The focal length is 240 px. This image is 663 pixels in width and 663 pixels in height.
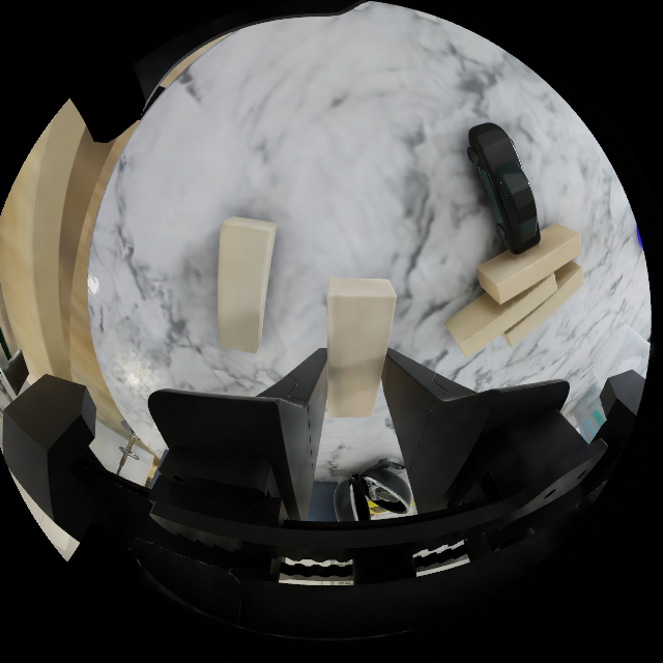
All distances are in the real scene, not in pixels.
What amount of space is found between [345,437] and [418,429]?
0.170 meters

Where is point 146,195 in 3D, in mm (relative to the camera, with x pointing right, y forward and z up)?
(-105, 94, 78)

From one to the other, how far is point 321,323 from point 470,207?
109 mm

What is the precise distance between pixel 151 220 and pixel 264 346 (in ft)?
0.359

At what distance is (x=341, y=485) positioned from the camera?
0.781 feet

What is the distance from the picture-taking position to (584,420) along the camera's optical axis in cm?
19.6

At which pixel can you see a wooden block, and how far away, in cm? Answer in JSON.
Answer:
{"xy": [357, 376], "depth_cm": 10.7}

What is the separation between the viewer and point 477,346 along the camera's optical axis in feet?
0.404

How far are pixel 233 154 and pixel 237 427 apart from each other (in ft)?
0.385

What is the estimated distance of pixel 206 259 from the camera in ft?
0.393

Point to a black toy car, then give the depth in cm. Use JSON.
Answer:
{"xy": [512, 225], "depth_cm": 9.1}

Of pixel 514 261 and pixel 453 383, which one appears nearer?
pixel 453 383

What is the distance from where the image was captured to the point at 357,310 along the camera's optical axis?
86mm

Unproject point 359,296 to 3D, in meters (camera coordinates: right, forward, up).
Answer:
(0.010, 0.083, 0.012)

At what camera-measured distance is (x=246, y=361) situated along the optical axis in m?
0.163

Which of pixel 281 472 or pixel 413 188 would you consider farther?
pixel 413 188

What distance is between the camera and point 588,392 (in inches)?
8.07

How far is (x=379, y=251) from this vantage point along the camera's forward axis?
0.388 ft

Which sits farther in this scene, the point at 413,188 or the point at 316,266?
the point at 316,266
